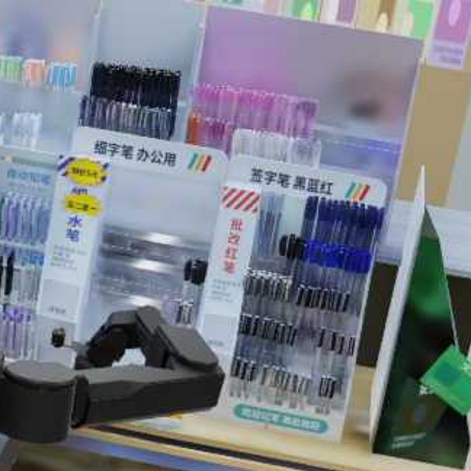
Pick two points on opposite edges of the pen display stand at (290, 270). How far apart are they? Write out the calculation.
Real span ~ 53.3 cm
Edge pixels: (261, 428), (310, 167)
Apparent span = sqrt((310 - 261)**2 + (428 - 167)**2) = 266 px
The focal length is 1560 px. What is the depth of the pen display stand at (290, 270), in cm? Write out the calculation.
Depth = focal length * real span / apparent span = 1560 * 53.3 / 266 = 312.6 cm
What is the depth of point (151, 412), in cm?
267.7
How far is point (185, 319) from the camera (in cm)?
311.5
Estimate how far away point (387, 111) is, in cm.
318.4
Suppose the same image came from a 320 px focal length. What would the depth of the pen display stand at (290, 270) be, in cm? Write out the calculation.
Depth = focal length * real span / apparent span = 320 * 53.3 / 266 = 64.1 cm
